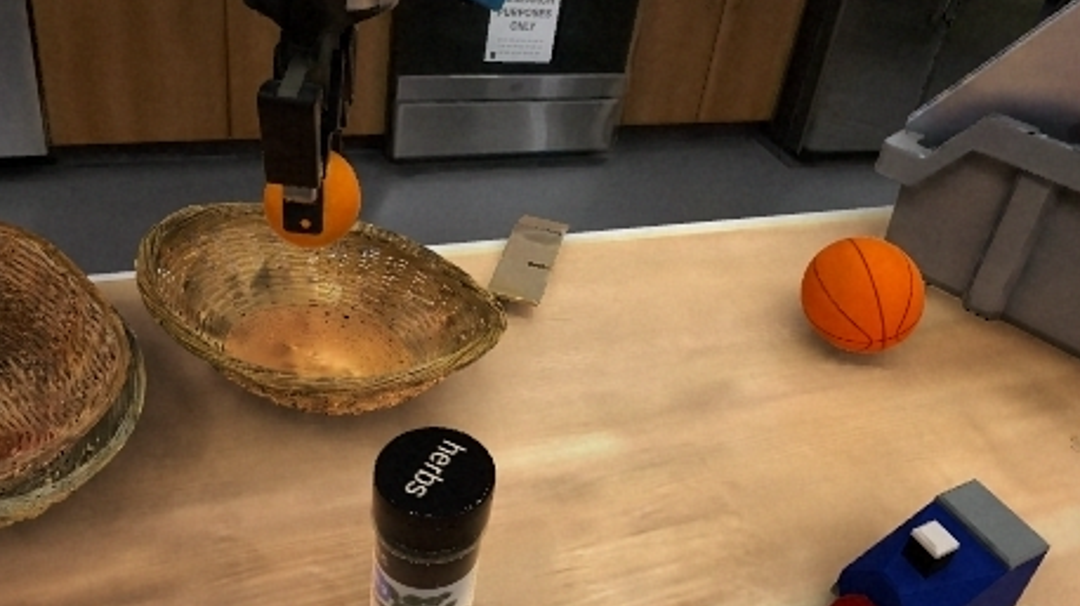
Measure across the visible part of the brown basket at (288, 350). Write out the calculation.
Physical size ≈ 21.8 cm
Edge pixels: (137, 282), (497, 344)
Size in pixels = sqrt((497 - 137)^2 + (344 - 282)^2) = 365 px
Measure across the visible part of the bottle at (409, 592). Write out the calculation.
Physical size ≈ 4.5 cm
Edge pixels: (370, 588), (473, 600)
Size in pixels = sqrt((473 - 370)^2 + (600 - 588)^2) = 104 px
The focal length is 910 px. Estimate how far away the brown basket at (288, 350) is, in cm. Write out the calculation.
Depth = focal length * physical size / size in pixels = 910 * 21.8 / 365 = 54.4 cm
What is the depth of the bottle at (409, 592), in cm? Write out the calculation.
Depth = focal length * physical size / size in pixels = 910 * 4.5 / 104 = 39.4 cm
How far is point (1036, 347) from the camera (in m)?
0.734
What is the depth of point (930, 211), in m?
0.763
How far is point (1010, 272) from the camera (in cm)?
72.5
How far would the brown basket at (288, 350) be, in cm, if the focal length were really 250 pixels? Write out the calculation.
Depth = focal length * physical size / size in pixels = 250 * 21.8 / 365 = 14.9 cm
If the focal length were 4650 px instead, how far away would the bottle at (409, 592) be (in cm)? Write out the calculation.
Depth = focal length * physical size / size in pixels = 4650 * 4.5 / 104 = 201.2 cm
